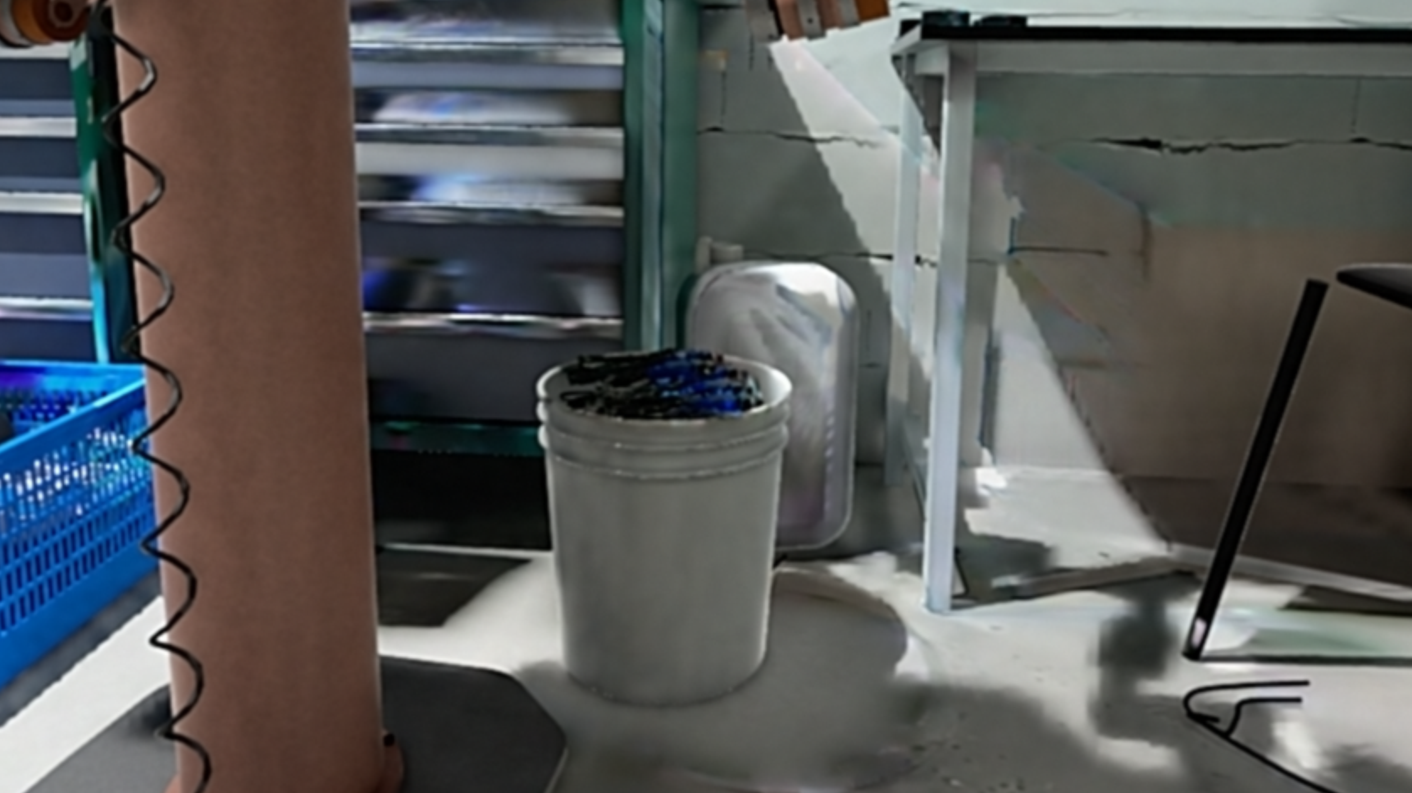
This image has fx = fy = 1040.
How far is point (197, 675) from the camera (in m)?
0.830
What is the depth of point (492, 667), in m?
1.228
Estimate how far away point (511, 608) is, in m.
1.366
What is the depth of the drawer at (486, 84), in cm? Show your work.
Actual size ≈ 10.5 cm
Opposite edges: (486, 124), (487, 45)
Size in the image = √((487 − 486)² + (124 − 45)²) = 79 px
Distance from the camera = focal length × actual size ÷ size in the image = 1040 × 10.5 ÷ 79 = 138.2 cm
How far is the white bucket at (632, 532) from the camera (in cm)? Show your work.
Actual size ≈ 25.2 cm
Opposite edges: (553, 534), (774, 526)
Size in the image = √((774 − 553)² + (534 − 526)²) = 221 px
Distance from the camera = focal length × actual size ÷ size in the image = 1040 × 25.2 ÷ 221 = 118.6 cm
